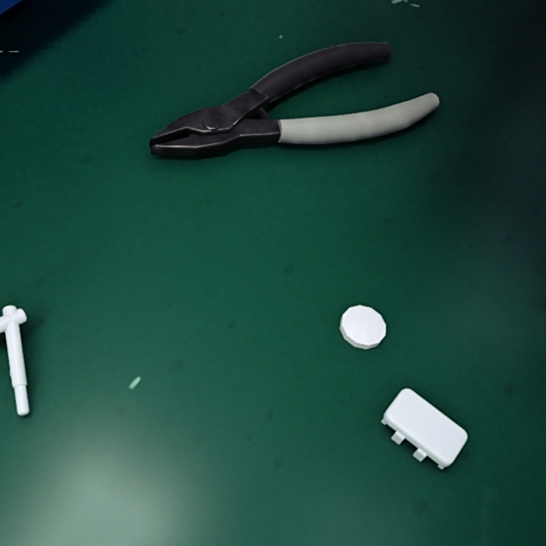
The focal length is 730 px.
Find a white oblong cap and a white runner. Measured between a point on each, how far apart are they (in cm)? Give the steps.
White oblong cap: pixel (424, 425), depth ~ 21.8 cm
White runner: pixel (16, 350), depth ~ 20.4 cm
Gap across the image ~ 12.0 cm
Depth gap = 21.8 - 20.4 = 1.4 cm
Distance = sqrt(gap across the image**2 + depth gap**2) = sqrt(12.0**2 + 1.4**2) = 12.1 cm
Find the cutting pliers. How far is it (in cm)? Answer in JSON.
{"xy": [235, 119], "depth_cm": 27.5}
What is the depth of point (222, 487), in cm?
20.2
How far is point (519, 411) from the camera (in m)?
0.236
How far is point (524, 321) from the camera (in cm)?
25.8
